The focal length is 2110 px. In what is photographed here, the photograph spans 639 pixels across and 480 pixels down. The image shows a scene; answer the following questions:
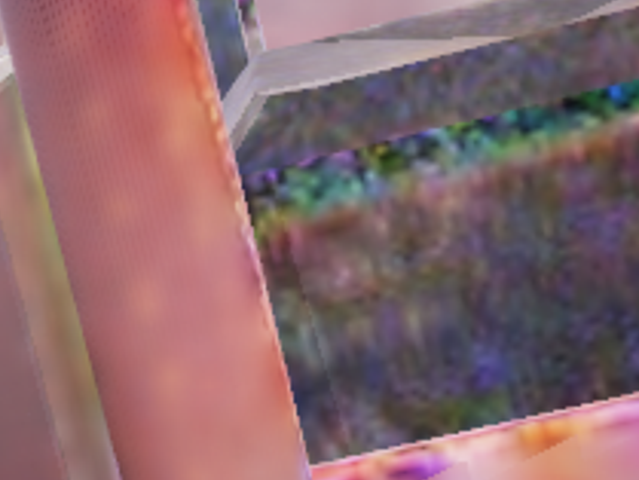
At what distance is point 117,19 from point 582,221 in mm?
227

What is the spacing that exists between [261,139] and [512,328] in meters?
0.12

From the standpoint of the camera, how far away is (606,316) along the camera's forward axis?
2.619 ft

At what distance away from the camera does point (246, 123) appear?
32.54 inches

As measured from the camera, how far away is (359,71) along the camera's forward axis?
865 mm

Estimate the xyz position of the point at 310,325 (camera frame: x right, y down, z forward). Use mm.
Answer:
(-3, 33, 805)

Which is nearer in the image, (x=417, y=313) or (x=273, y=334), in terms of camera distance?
(x=273, y=334)

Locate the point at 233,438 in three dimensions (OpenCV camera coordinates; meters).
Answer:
(-0.027, 0.063, 0.671)

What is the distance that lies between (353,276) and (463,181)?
5.5 cm

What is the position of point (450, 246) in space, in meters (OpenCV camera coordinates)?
(0.050, 0.002, 0.799)

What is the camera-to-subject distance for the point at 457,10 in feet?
3.12

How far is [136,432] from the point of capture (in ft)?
2.21

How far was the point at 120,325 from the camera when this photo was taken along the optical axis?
666 millimetres

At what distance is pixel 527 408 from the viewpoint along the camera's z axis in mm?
803

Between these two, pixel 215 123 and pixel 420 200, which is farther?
pixel 420 200

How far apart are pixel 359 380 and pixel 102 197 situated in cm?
18.3

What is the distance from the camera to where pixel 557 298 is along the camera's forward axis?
0.80m

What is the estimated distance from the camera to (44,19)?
0.65m

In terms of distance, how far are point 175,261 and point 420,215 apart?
16.2cm

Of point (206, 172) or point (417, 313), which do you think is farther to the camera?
point (417, 313)

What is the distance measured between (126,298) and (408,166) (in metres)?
0.17
